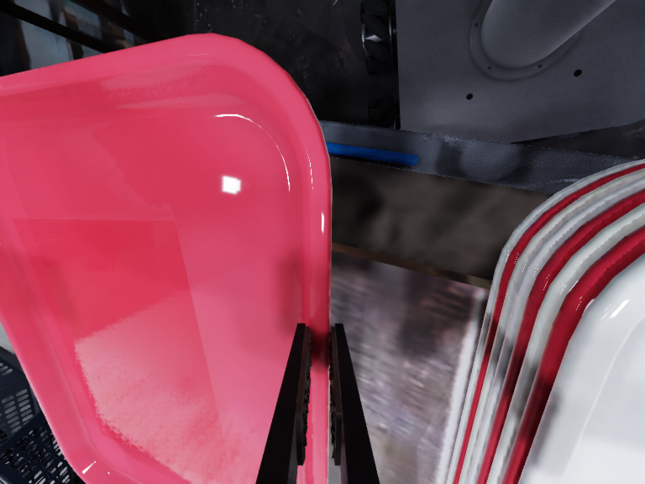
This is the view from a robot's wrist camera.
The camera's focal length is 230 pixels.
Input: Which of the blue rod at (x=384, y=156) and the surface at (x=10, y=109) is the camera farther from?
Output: The blue rod at (x=384, y=156).
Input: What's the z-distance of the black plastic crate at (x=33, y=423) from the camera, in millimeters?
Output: Approx. 363 mm.
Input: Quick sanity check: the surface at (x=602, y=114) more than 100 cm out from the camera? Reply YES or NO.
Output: NO.
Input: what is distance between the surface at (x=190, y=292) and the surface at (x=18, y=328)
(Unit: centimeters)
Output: Approx. 24 cm.
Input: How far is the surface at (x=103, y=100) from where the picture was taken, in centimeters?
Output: Approx. 13 cm.
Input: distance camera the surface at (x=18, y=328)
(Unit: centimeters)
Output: Approx. 24 cm.
